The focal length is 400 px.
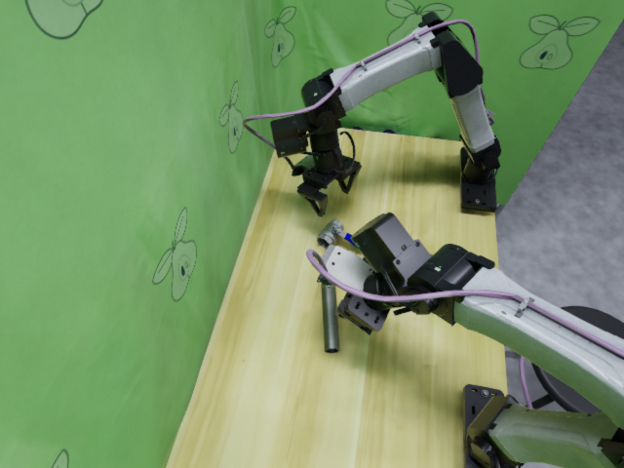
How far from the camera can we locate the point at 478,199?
3.128ft

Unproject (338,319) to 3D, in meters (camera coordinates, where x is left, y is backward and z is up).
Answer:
(-0.057, -0.846, -0.182)

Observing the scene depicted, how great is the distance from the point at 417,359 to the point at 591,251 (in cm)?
143.7

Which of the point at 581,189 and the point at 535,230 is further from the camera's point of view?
the point at 581,189

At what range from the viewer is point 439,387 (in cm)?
76.6

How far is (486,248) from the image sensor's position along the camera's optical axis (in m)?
0.94

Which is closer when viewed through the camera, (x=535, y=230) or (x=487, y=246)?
(x=487, y=246)

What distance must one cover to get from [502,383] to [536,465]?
2.731 feet

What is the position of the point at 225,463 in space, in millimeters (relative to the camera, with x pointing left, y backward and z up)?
(153, -703, -408)

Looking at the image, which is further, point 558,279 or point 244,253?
point 558,279

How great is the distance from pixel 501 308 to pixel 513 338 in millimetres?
32

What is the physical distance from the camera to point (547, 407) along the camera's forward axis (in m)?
1.42

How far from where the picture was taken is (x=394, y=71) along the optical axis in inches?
26.42

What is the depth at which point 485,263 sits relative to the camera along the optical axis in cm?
43.6

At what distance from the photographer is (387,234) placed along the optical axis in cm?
49.3

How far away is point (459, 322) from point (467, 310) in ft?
0.10

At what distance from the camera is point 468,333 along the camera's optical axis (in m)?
0.82
